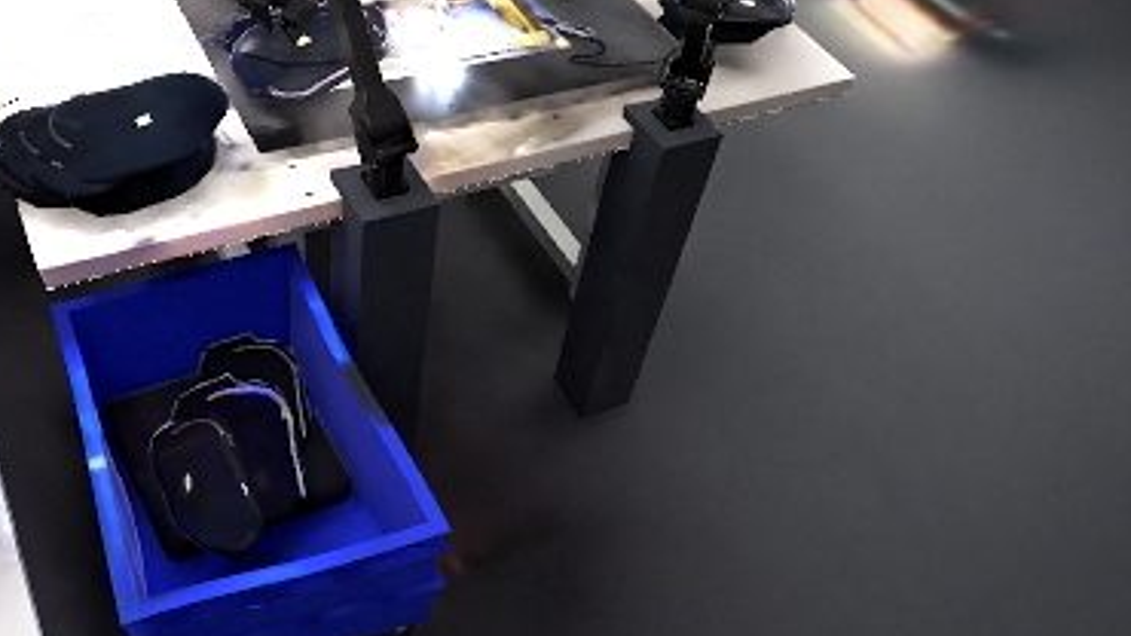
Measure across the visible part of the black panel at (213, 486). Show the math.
Real size ≈ 14.1 cm
Edge pixels: (165, 504), (247, 474)
Apparent size = √((247 - 165)² + (504 - 474)²) = 87 px
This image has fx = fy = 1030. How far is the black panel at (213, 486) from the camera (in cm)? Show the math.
Depth = focal length · real size / apparent size = 1030 · 14.1 / 87 = 166.9 cm
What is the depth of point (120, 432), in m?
1.785
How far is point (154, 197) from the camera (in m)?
1.622
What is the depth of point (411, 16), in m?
2.077
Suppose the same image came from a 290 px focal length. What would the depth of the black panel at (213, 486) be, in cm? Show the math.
Depth = focal length · real size / apparent size = 290 · 14.1 / 87 = 47.0 cm
